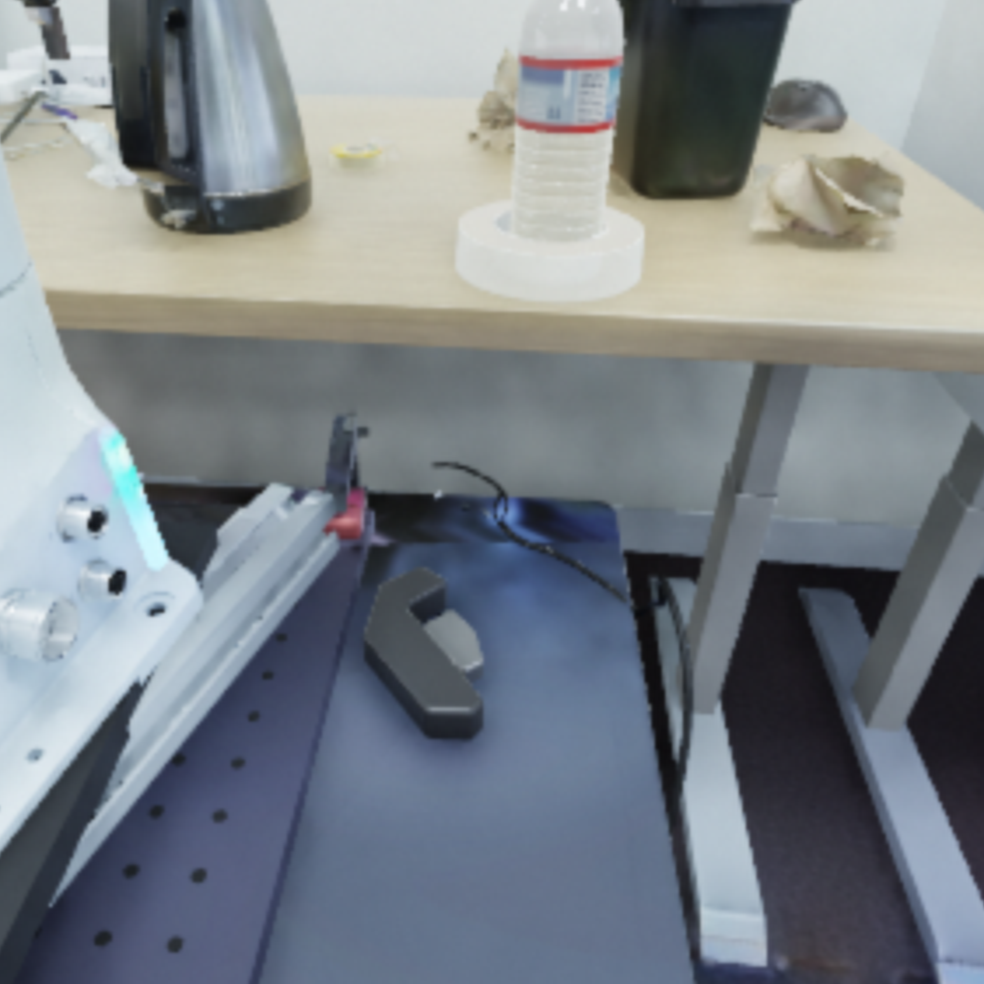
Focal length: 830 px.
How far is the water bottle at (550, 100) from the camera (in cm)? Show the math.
Physical span ≈ 6.2 cm
Opposite edges: (514, 98), (616, 104)
Apparent span = √((616 − 514)² + (104 − 98)²) = 102 px
Distance = focal length × physical span ÷ apparent span = 830 × 6.2 ÷ 102 = 50.5 cm
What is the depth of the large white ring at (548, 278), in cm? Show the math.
Physical span ≈ 12.3 cm
Opposite edges: (455, 246), (640, 259)
Apparent span = √((640 − 455)² + (259 − 246)²) = 185 px
Distance = focal length × physical span ÷ apparent span = 830 × 12.3 ÷ 185 = 55.2 cm
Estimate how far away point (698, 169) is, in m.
0.70
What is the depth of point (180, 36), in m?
0.58
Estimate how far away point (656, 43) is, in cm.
65.2
